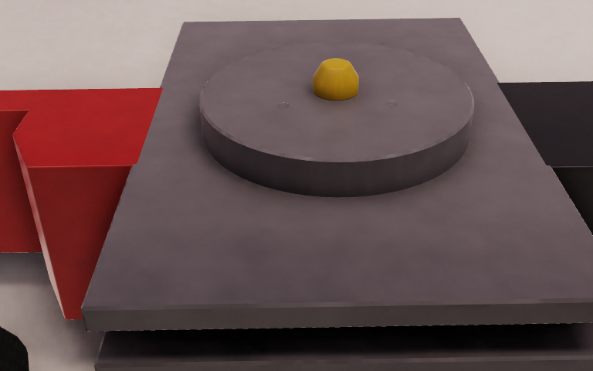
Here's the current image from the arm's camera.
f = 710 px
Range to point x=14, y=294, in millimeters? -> Estimated at 120 millimeters.
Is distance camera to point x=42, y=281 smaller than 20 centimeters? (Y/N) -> Y.
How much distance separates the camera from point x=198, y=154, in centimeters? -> 9.0 centimeters from the camera.
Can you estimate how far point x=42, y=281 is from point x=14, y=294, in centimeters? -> Looks like 0.5 centimeters.
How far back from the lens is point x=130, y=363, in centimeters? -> 7.0 centimeters from the camera.
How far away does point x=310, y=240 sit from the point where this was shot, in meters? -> 0.074 meters from the camera.
